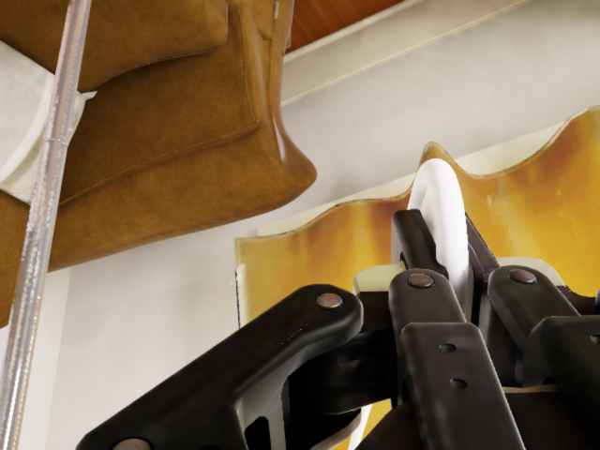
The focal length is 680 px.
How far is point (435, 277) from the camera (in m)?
0.130
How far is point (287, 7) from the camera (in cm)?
173.7
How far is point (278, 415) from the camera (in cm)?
11.0
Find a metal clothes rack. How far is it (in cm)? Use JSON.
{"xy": [24, 343], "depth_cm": 56.7}
